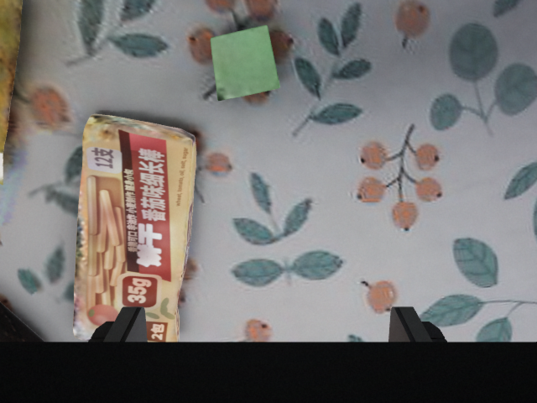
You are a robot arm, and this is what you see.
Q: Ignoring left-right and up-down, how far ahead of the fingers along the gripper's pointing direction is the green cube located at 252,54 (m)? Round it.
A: Approximately 0.14 meters
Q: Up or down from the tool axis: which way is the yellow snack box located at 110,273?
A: Down
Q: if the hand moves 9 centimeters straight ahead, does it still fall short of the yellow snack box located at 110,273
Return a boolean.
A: True
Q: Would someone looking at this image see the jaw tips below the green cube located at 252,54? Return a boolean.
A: True
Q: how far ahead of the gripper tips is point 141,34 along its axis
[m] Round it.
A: Approximately 0.18 meters
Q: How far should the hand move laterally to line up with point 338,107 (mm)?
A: Right 46 millimeters
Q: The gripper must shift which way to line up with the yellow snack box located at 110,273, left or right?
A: Left
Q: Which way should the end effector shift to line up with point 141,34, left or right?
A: Left
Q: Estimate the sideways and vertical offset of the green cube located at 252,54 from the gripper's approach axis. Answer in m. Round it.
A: Left 0.01 meters and up 0.09 meters
